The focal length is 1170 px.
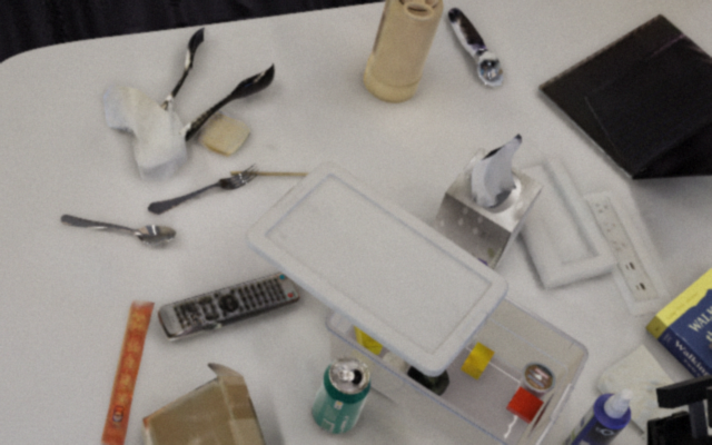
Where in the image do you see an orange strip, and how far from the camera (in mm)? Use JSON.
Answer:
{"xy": [121, 382], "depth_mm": 1588}

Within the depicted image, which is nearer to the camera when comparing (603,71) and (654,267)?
(654,267)

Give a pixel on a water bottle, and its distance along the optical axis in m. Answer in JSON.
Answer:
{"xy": [388, 77], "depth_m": 1.918}

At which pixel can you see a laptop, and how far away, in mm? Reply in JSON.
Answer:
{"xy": [636, 129], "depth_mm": 2015}

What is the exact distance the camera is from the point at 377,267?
1631 millimetres

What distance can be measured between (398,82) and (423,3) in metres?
0.19

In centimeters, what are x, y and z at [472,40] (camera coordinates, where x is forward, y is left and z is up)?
(204.3, -20.3, 31.7)

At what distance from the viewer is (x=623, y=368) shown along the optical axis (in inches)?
68.23

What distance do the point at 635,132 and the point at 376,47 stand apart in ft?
1.57

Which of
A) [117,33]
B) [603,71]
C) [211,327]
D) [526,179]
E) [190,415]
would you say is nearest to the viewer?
[190,415]

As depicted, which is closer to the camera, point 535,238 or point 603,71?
point 535,238

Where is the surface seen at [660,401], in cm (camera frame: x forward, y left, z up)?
(151.3, -39.3, -23.0)

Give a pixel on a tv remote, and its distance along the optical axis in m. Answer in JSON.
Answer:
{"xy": [264, 292], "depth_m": 1.688}

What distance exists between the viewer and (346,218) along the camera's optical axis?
65.88 inches

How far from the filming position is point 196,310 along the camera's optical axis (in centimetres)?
165.0

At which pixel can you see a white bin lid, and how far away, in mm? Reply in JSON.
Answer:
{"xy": [402, 284], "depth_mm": 1621}

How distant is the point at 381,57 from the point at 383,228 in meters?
0.36

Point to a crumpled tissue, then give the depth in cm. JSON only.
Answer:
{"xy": [150, 135], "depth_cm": 178.9}

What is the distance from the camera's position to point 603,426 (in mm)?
1545

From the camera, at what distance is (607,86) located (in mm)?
2061

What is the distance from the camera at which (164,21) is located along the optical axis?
9.755 feet

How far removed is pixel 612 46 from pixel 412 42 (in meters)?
0.46

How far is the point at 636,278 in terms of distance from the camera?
1853mm
